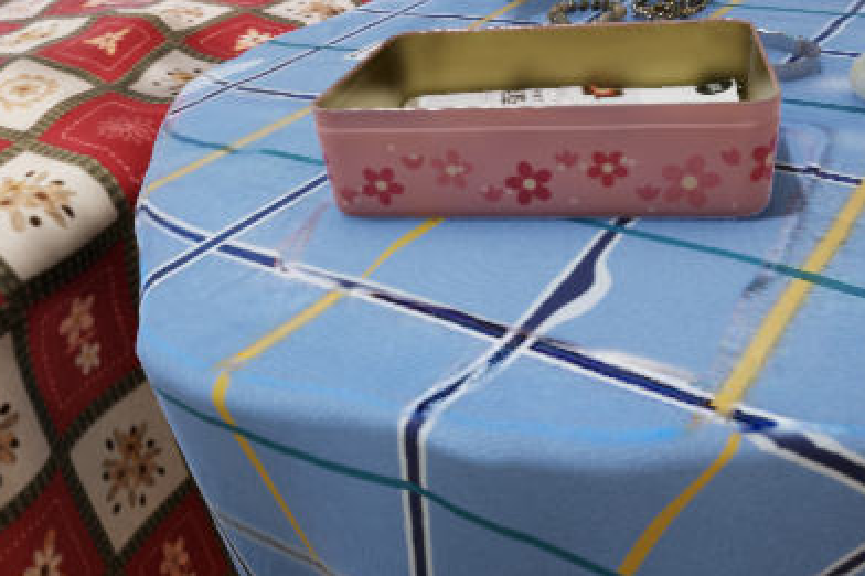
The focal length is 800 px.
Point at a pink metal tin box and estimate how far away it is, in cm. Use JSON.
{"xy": [618, 168], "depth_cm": 34.1}
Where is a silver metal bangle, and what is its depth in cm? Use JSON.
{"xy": [780, 43], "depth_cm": 50.0}
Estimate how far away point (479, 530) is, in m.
0.294
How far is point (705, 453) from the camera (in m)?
0.252
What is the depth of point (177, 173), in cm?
45.1
